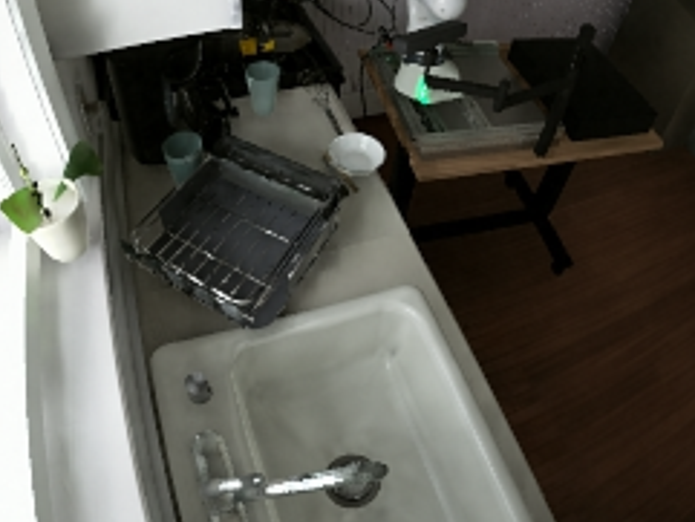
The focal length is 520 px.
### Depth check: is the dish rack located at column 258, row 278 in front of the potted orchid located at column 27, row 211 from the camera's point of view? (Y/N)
N

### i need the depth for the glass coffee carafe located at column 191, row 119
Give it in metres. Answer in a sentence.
I'd estimate 1.16 m.

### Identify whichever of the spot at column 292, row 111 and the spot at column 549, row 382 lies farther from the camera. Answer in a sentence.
The spot at column 549, row 382 is farther.

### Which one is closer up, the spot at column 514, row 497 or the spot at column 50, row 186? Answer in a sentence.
I'd say the spot at column 50, row 186.

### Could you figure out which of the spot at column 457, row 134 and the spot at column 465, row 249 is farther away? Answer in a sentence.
The spot at column 465, row 249 is further.

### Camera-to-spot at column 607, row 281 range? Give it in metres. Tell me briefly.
Close to 2.24 m.

